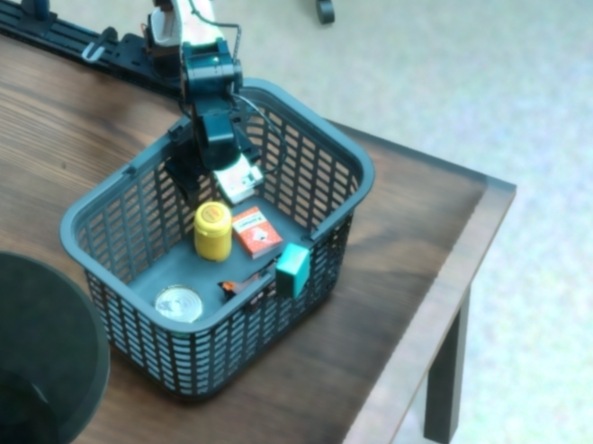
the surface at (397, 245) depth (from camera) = 455 cm
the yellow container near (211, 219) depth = 443 cm
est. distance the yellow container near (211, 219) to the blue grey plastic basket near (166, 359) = 27 cm
